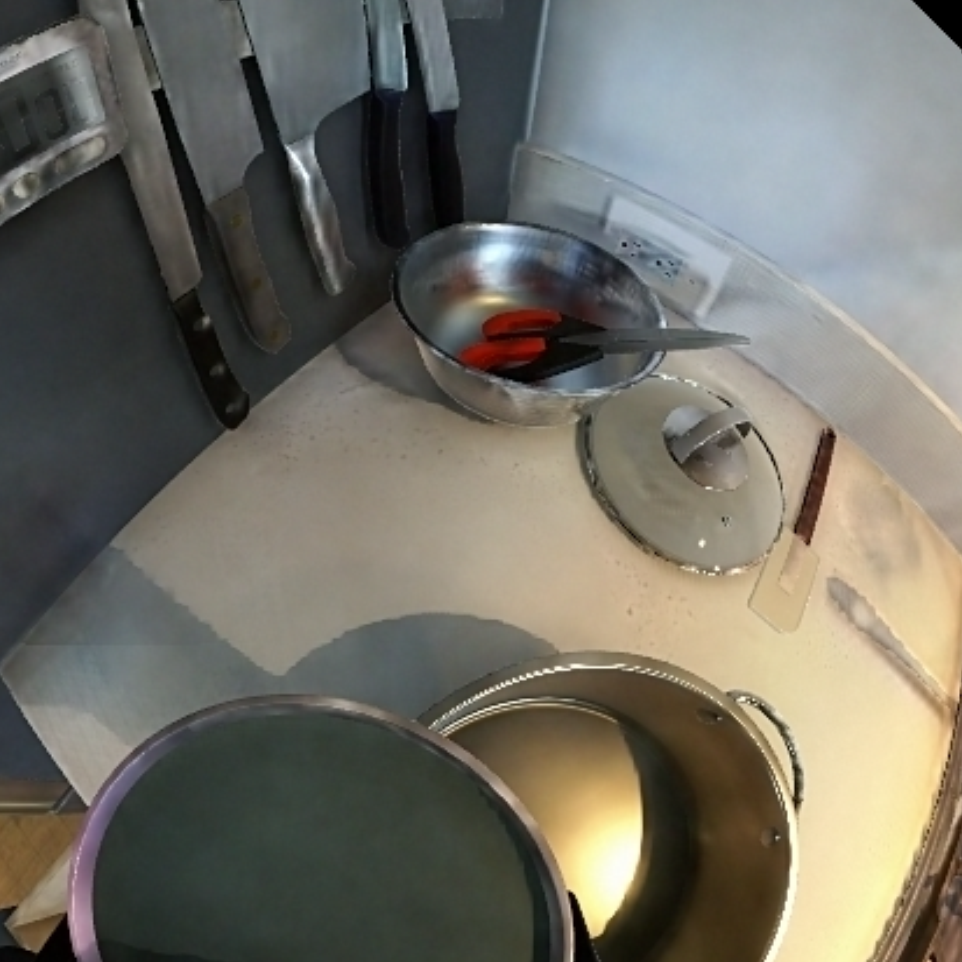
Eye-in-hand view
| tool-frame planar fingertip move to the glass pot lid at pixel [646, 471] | Right by 17 centimetres / up by 8 centimetres |
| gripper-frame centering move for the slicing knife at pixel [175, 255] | Left by 10 centimetres / up by 19 centimetres |
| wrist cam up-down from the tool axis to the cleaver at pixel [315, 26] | Up by 31 centimetres |
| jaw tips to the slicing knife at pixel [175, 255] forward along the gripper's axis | 15 centimetres |
